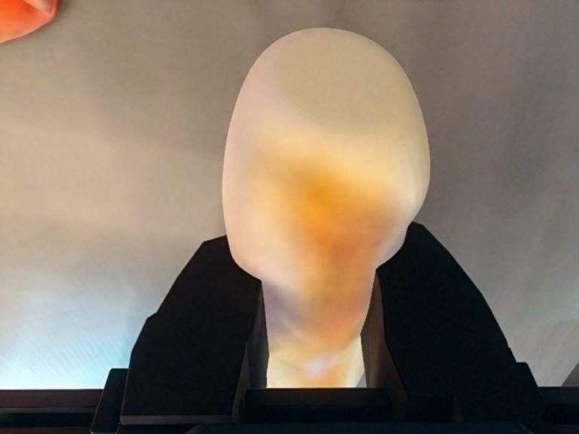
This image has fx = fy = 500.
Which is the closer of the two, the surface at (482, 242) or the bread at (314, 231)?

bread at (314, 231)

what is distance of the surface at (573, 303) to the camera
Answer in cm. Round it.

25

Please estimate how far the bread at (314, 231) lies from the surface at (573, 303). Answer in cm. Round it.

22

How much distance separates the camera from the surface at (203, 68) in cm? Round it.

15

